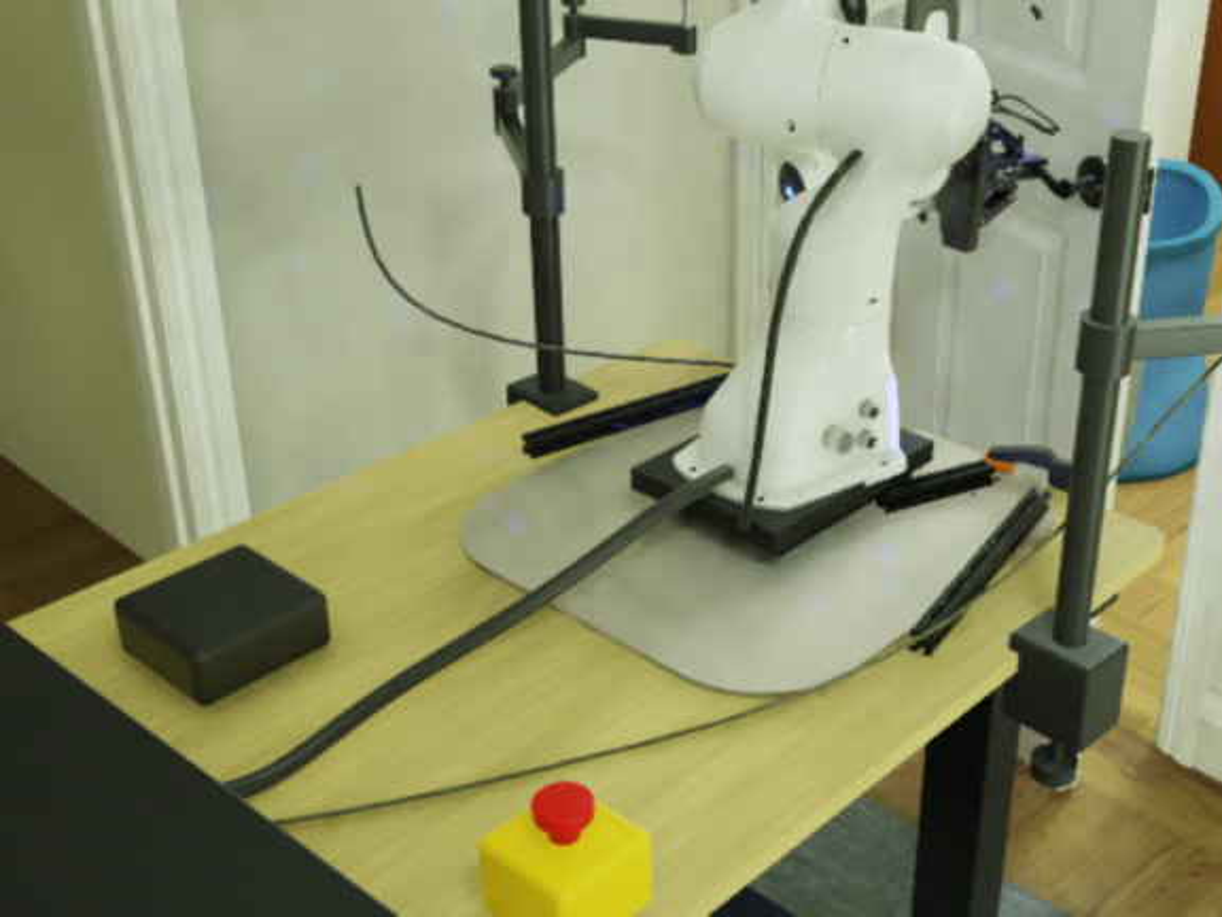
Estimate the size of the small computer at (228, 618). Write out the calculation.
Actual size ~ 13.6 cm
Opposite edges: (140, 663), (305, 580)
Apparent size = sqrt((305 - 140)**2 + (663 - 580)**2) = 185 px
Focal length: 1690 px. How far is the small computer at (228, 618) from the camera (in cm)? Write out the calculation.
Depth = focal length * actual size / apparent size = 1690 * 13.6 / 185 = 124.2 cm
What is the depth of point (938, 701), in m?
1.309
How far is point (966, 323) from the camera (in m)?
2.361
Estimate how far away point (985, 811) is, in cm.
168.9
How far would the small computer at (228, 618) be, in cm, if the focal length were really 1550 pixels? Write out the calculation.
Depth = focal length * actual size / apparent size = 1550 * 13.6 / 185 = 113.9 cm
